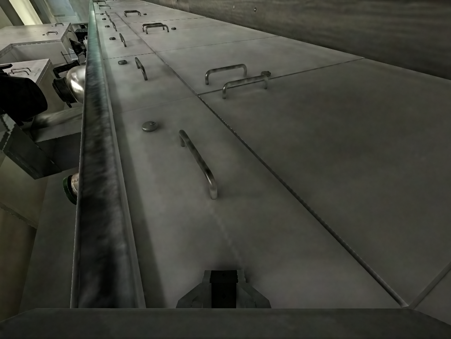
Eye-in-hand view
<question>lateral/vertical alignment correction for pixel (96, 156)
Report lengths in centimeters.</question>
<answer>Left by 16.4 cm / up by 9.8 cm.</answer>
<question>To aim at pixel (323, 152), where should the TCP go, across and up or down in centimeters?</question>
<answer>Right by 13.4 cm / up by 10.4 cm.</answer>
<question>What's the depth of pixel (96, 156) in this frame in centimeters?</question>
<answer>About 22.9 cm.</answer>
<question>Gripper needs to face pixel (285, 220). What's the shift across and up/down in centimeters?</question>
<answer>Right by 5.9 cm / up by 3.2 cm.</answer>
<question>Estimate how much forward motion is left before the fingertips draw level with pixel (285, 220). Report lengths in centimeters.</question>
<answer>About 3.9 cm.</answer>
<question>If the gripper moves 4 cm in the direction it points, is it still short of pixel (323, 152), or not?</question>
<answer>Yes.</answer>
